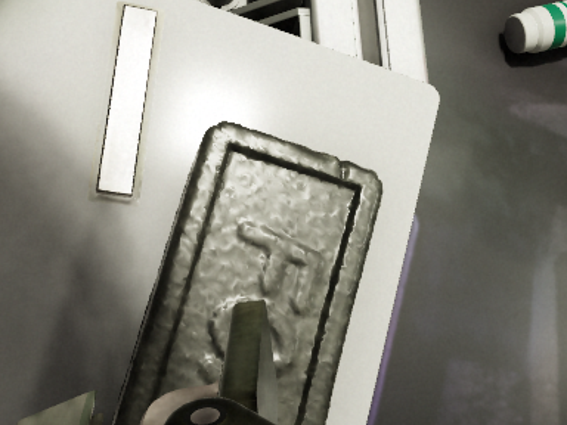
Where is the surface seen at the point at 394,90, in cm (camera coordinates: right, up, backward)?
(3.5, 3.9, -25.6)

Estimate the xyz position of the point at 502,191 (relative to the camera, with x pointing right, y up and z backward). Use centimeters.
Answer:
(8.8, 0.9, -32.1)

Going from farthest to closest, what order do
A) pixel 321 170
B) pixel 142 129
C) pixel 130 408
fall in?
pixel 142 129
pixel 321 170
pixel 130 408

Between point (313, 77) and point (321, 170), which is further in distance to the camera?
point (313, 77)

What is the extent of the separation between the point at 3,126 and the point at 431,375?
17.0 centimetres

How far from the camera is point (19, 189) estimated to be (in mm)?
226

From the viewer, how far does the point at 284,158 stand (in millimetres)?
213

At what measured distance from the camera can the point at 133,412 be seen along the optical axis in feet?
0.627

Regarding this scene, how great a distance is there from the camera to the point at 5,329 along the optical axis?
217mm

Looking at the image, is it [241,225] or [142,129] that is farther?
[142,129]

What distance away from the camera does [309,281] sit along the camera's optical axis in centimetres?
20.8

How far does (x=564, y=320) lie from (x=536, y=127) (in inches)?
3.18

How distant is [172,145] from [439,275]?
0.122 metres

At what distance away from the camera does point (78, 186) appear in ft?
0.751

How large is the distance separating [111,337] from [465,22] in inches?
8.07

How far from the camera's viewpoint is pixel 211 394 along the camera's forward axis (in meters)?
0.127

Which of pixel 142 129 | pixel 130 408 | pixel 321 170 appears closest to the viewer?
pixel 130 408

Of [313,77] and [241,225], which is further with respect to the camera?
[313,77]

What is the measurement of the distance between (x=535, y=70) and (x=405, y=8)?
9.5 centimetres

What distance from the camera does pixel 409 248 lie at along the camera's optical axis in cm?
30.6

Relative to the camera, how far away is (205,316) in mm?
201

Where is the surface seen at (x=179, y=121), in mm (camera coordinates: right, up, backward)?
(-30, 27, -239)

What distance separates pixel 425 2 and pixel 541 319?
0.139m
